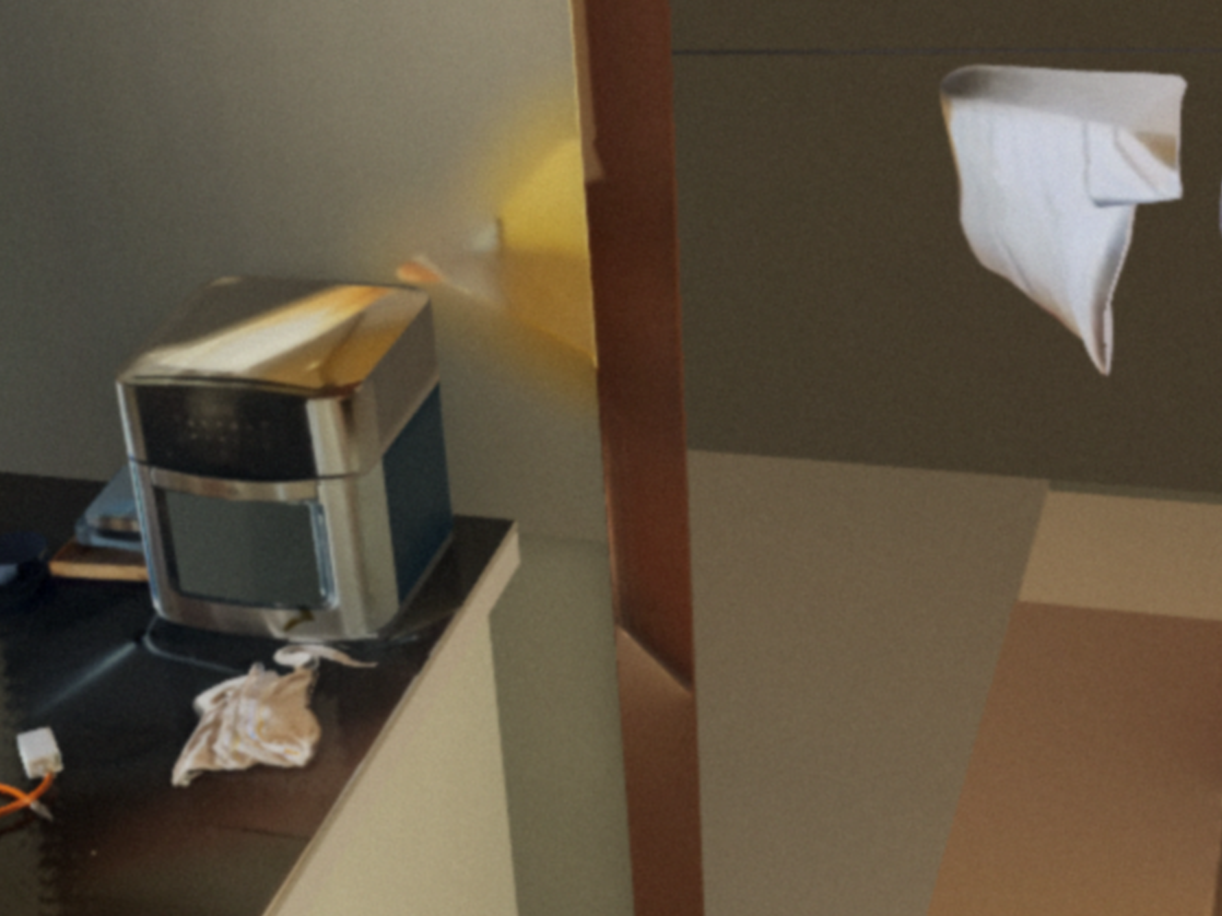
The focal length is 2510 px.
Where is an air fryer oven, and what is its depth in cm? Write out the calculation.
Location: (337, 530)
Edge pixels: (266, 275), (304, 644)
Apparent size = sqrt((304 - 266)^2 + (644 - 275)^2) = 371 px
Real size ≈ 48.5 cm
Distance from the camera = focal length * real size / apparent size = 2510 * 48.5 / 371 = 328.1 cm
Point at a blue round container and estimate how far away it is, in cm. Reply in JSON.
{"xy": [18, 562], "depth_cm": 344.1}
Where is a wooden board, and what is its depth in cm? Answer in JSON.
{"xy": [116, 569], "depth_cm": 337.8}
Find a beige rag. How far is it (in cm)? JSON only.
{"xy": [274, 724], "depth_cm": 301.5}
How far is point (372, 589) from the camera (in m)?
3.137
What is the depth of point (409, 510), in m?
3.216
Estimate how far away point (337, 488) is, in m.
3.059
